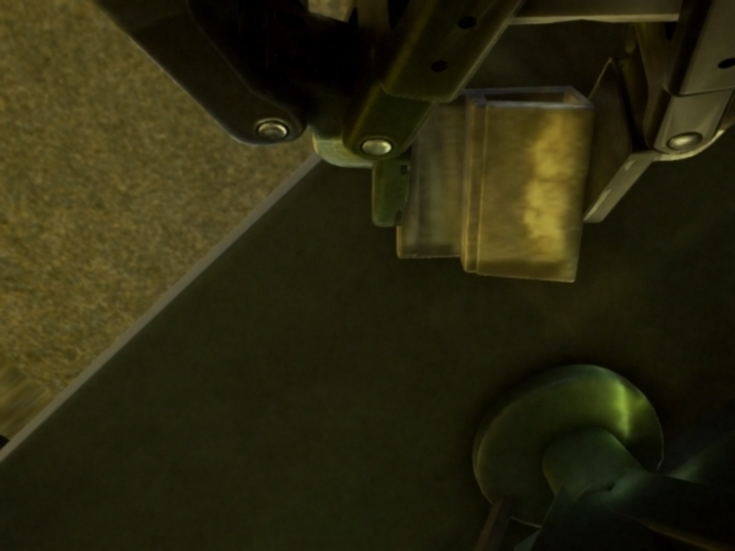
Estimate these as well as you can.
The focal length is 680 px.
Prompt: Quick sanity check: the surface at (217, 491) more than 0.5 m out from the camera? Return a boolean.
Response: False

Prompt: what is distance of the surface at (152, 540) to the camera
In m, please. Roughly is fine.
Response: About 0.26 m

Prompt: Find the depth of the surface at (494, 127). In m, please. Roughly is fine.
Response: About 0.15 m

